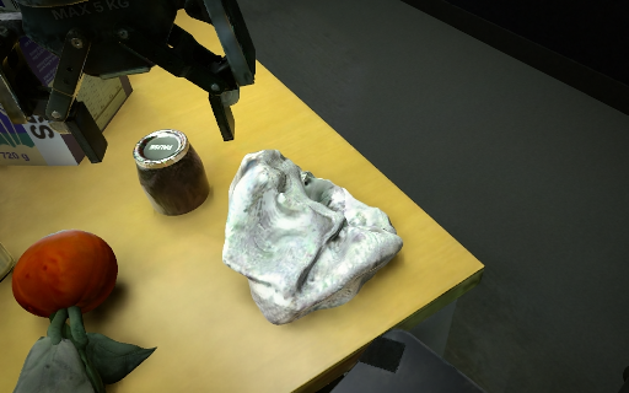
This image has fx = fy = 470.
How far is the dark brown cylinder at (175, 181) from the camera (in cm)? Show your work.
Real span: about 9.1 cm
Opposite edges: (151, 133), (190, 211)
Span in pixels = sqrt((190 - 151)^2 + (211 - 133)^2) = 87 px
Distance from the camera = focal length * real span / span in pixels = 470 * 9.1 / 87 = 49.2 cm
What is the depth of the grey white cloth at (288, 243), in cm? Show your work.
Real span: about 13.7 cm
Opposite edges: (228, 208), (361, 287)
Span in pixels = sqrt((361 - 228)^2 + (287 - 208)^2) = 155 px
Distance from the camera = focal length * real span / span in pixels = 470 * 13.7 / 155 = 41.5 cm
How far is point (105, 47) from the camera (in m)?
0.261
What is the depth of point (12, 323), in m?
0.428
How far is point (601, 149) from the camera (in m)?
1.582
